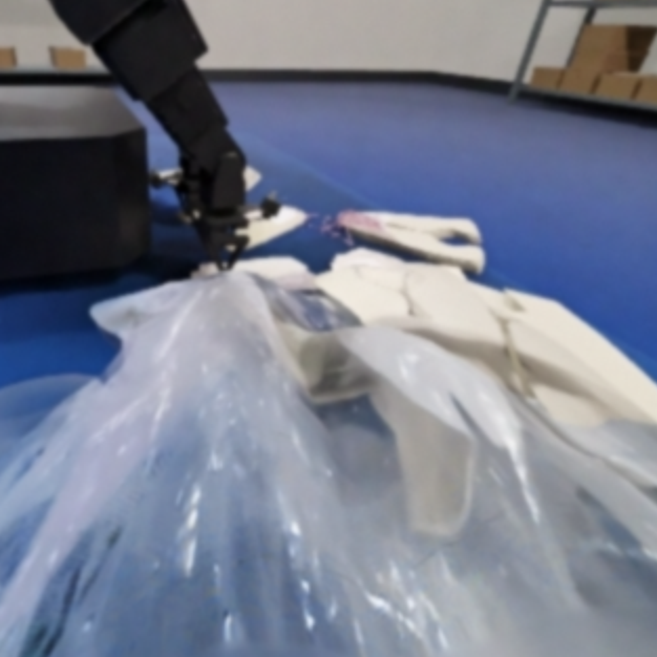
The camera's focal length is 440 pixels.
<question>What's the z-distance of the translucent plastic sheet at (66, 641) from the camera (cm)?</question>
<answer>24.6</answer>
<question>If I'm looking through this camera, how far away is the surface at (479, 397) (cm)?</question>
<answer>51.5</answer>
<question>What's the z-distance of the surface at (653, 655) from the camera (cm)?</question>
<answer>36.1</answer>
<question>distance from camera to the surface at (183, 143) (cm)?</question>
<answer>57.1</answer>
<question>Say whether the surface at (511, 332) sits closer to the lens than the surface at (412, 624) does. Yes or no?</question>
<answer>No.</answer>
